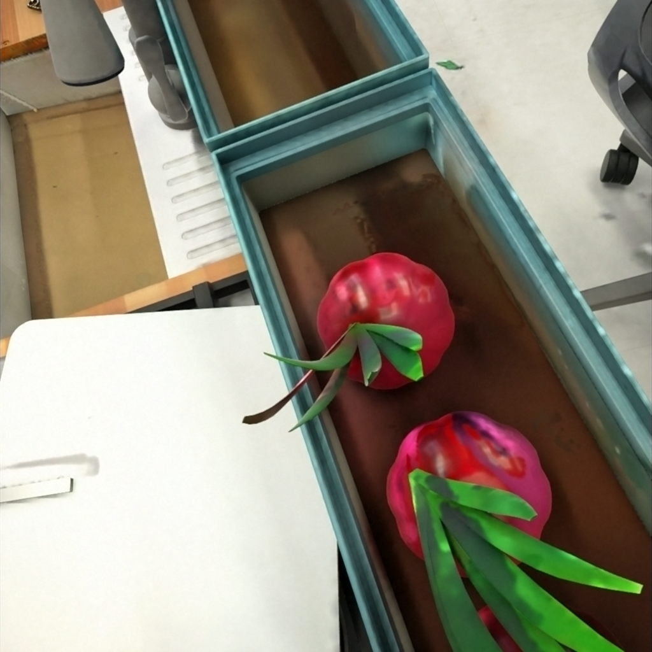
Input: Tell me whether the spot at pixel (x=100, y=248) is closer to the camera than the red vegetable at (x=458, y=464).
Output: No
Input: Tell me whether the faucet handle at (x=168, y=95) is closer to the camera than the spot at pixel (x=420, y=453).
Output: No
Input: Tell me whether the spot at pixel (x=614, y=424) is closer to the camera than the spot at pixel (x=491, y=86).
Output: Yes
Input: Tell me whether the spot at pixel (x=602, y=253) is closer to the camera than the spot at pixel (x=155, y=493).
Output: No
Input: How far away from the viewer does the spot at pixel (x=423, y=278) sit in centimetres?
Output: About 18.4 centimetres.
Input: Determine the distance from the red vegetable at (x=458, y=464) to the faucet handle at (x=168, y=95). In centimetres, please.
Output: About 34.1 centimetres apart.
Input: Please give distance of the spot at pixel (x=100, y=248) from the spot at pixel (x=155, y=493). In centimetres, please.
Output: It's about 31.7 centimetres.
